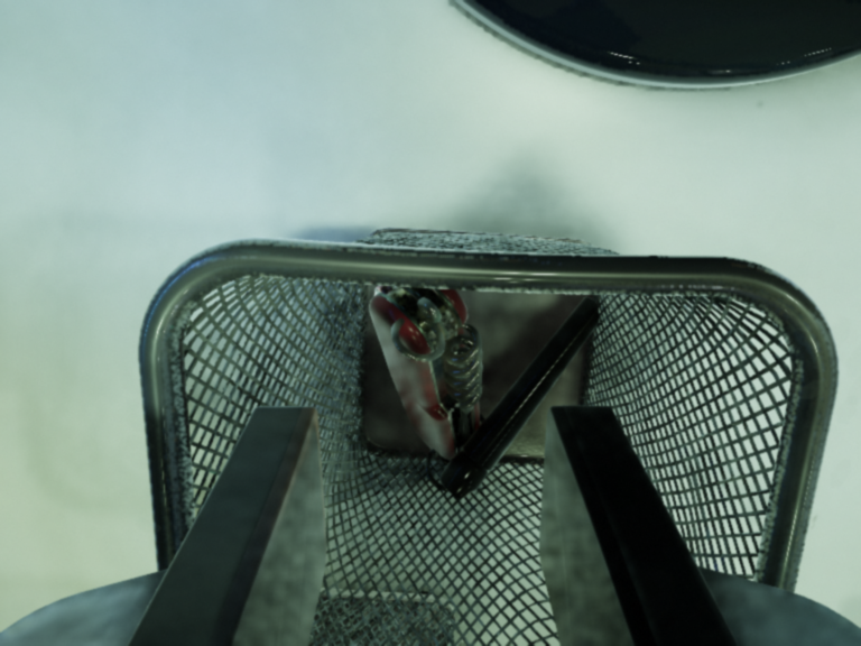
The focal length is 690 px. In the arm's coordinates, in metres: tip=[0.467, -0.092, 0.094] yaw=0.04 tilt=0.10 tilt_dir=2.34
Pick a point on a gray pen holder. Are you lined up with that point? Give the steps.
Gray pen holder: pixel (506, 302)
Where the gripper would land: (449, 346)
Offset right in the picture ≈ 0.009 m
Offset up in the picture ≈ 0.018 m
Picture right, in the arm's axes = (cos(yaw), sin(yaw)) = (cos(0.04), sin(0.04)) = (0.999, 0.040)
Picture up, in the arm's axes = (-sin(yaw), cos(yaw)) = (-0.040, 0.999)
Move = offset right * picture right + offset up * picture up = 0.009 * (0.999, 0.040) + 0.018 * (-0.040, 0.999) = (0.008, 0.018) m
Target = tip + move = (0.467, -0.092) + (0.008, 0.018) = (0.475, -0.074) m
Distance to move = sqrt(0.008^2 + 0.018^2) = 0.01970 m
Lined up (within 0.02 m)? 0.01970 < 0.02, so yes
